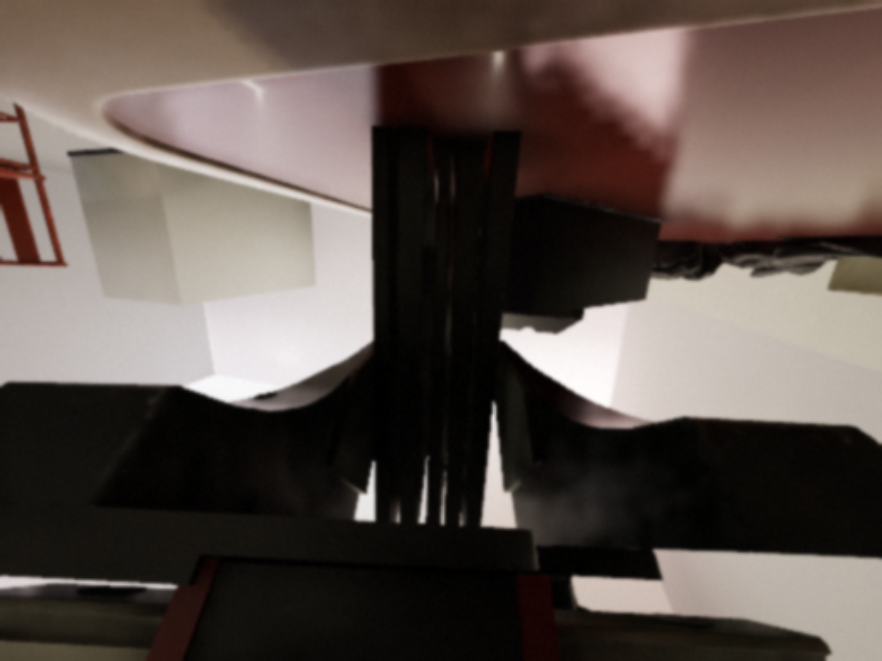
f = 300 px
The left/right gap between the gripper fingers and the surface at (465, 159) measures 7 mm right.
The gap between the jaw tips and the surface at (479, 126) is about 83 mm.
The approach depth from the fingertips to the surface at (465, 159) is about 17 mm.
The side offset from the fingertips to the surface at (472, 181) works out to 9 mm right.
